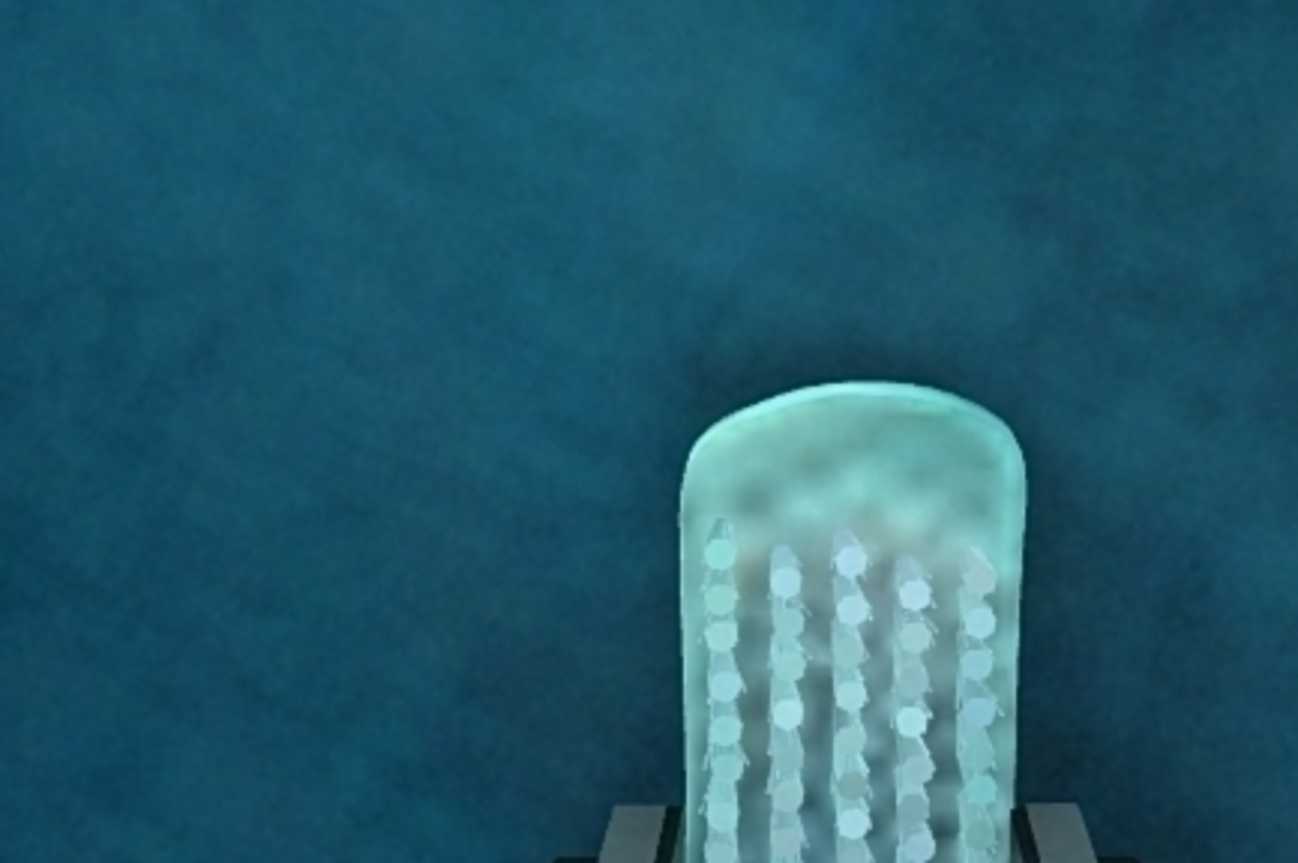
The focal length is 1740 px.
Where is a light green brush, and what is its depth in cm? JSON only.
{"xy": [894, 843], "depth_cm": 16.5}
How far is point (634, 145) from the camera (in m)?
0.19
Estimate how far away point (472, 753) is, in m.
0.20
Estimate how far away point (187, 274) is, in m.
0.19
